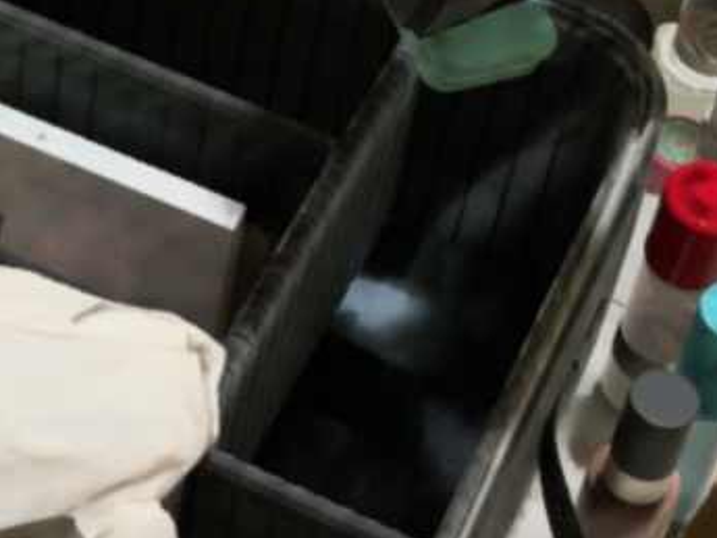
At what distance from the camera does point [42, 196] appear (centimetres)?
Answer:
about 129 cm
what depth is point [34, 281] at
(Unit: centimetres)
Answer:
about 119 cm
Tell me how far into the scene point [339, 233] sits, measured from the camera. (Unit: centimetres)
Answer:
about 129 cm
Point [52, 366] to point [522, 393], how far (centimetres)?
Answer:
about 17 cm
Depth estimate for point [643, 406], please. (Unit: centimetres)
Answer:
about 122 cm
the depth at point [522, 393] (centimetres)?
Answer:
about 116 cm
